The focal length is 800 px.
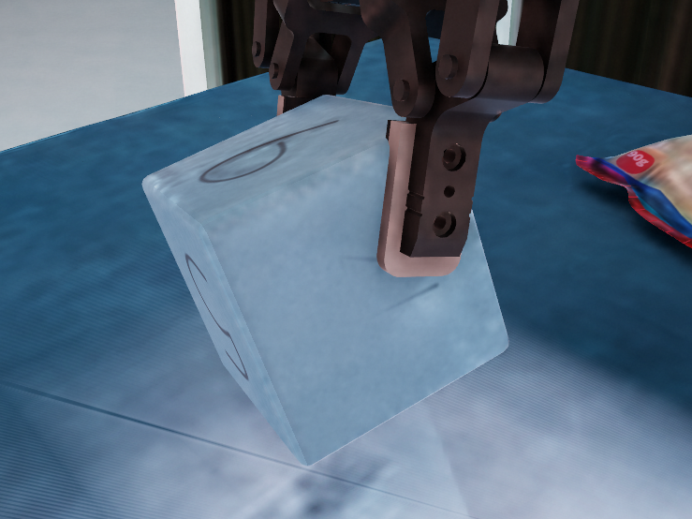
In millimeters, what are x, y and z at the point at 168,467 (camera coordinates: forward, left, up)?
(269, 60, -70)

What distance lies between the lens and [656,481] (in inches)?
10.49

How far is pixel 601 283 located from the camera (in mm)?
368

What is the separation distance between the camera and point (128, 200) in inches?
17.36

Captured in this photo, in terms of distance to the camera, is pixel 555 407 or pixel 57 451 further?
pixel 555 407

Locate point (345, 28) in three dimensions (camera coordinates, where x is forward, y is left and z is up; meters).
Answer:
(0.245, 0.000, 0.071)

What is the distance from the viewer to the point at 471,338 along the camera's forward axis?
0.218 metres

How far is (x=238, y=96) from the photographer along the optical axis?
58.5 centimetres

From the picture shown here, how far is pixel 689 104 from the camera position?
0.562 m

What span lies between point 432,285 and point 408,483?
0.285 ft

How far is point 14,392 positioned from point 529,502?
7.51 inches

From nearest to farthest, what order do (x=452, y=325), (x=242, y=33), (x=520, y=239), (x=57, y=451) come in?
(x=452, y=325)
(x=57, y=451)
(x=520, y=239)
(x=242, y=33)

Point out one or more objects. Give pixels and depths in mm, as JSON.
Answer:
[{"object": "snack bag", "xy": [674, 189], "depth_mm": 405}, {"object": "light blue numbered cube", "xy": [374, 333], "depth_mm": 205}]

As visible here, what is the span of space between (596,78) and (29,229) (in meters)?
0.424

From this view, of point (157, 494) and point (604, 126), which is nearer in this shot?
point (157, 494)

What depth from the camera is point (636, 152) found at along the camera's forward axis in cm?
43.6

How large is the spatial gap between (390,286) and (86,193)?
295 millimetres

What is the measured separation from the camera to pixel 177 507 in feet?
0.834
